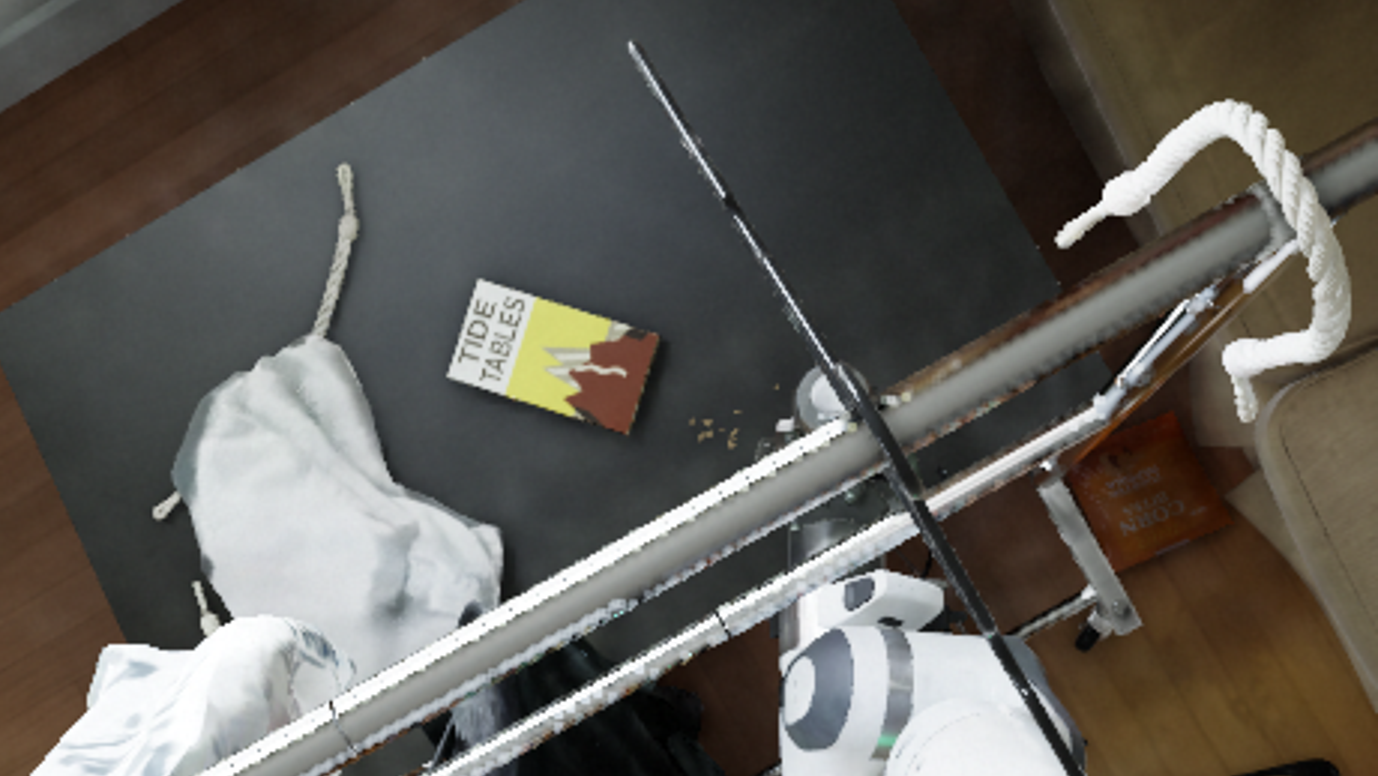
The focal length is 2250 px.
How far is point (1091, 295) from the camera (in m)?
0.766
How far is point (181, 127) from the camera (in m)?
2.517
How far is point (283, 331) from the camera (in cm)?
203.0
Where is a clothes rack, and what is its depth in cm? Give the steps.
Location: (747, 492)
Opposite edges: (469, 623), (500, 679)
Size in pixels = √((500 − 469)² + (679 − 623)²) = 64 px
Real size ≈ 2.3 cm
Depth = focal length × real size ÷ size in pixels = 2250 × 2.3 ÷ 64 = 80.9 cm
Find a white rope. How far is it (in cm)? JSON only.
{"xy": [1301, 346], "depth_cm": 82.9}
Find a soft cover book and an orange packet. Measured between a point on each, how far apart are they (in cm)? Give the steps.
Soft cover book: pixel (549, 364), depth ≈ 197.9 cm
Orange packet: pixel (1118, 480), depth ≈ 234.9 cm
Difference across the image ≈ 59.1 cm
Depth difference = 234.9 − 197.9 = 37.0 cm
Distance = √(difference across the image² + depth difference²) = √(59.1² + 37.0²) = 69.7 cm
